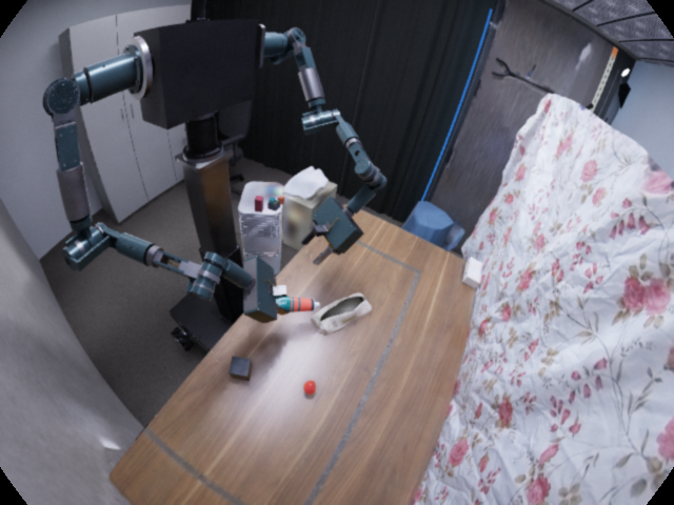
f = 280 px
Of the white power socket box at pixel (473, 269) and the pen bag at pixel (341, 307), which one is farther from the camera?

the white power socket box

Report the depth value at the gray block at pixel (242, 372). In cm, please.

roughly 68.2 centimeters

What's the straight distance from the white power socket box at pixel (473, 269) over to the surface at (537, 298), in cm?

roughly 60.6 centimeters

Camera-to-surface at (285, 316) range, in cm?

roughly 88.3 centimeters

